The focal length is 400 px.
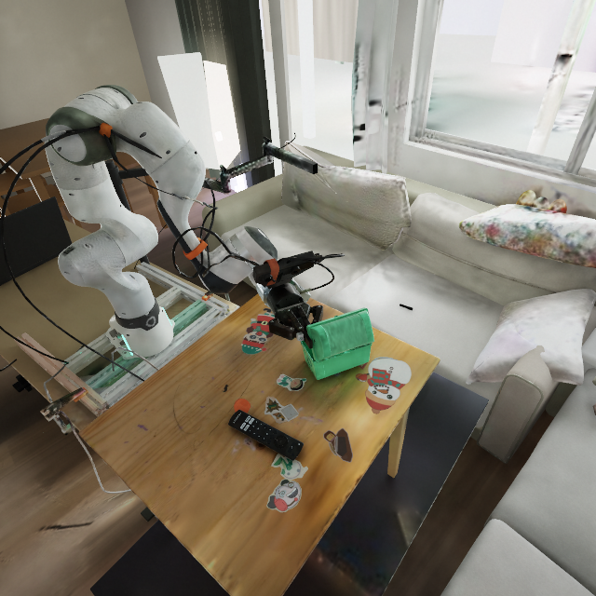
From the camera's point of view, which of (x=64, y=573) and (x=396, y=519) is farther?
(x=64, y=573)

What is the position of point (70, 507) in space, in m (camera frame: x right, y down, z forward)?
(-0.924, 0.853, 1.642)

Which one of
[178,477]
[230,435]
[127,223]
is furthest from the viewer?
[127,223]

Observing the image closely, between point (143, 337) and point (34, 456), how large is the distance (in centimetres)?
116.5

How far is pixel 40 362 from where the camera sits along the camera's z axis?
3.962 feet

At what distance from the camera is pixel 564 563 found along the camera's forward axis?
1.05m

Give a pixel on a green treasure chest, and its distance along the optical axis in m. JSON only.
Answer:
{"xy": [336, 348], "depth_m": 0.805}

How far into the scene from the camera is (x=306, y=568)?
1069 millimetres

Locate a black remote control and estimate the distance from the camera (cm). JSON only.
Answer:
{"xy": [261, 434], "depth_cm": 77.5}

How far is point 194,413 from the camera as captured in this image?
0.83 meters

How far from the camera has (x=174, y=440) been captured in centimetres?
79.2

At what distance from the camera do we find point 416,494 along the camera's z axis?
119.9 centimetres

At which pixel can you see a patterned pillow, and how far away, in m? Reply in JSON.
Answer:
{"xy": [523, 233], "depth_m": 1.767}

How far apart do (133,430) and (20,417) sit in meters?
1.61

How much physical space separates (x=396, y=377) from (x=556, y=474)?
754 mm

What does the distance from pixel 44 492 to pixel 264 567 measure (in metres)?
1.54

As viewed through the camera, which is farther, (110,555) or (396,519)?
(110,555)

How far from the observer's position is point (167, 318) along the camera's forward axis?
1.24 m

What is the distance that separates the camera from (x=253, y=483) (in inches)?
28.26

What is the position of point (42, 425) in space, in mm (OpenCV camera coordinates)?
(-1235, 614, 1954)

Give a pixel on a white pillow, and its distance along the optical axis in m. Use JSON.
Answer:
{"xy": [553, 317], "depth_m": 1.577}
